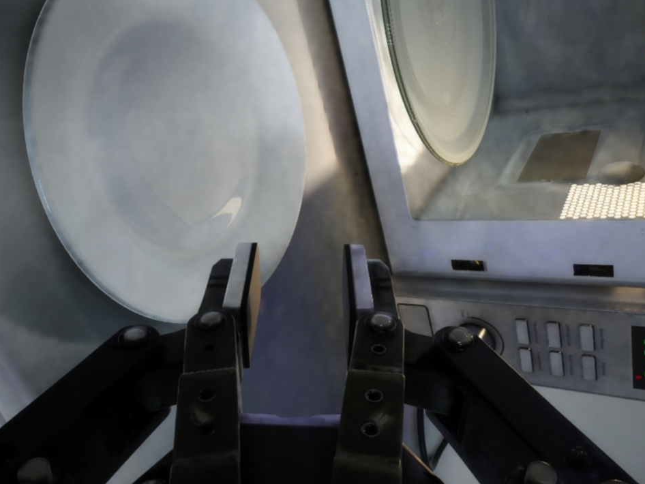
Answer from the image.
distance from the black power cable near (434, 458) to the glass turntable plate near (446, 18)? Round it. 44 cm
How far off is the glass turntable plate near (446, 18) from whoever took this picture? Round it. 50 cm
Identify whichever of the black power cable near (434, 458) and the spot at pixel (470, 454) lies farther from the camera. The black power cable near (434, 458)
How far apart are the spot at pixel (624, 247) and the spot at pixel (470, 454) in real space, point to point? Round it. 31 cm
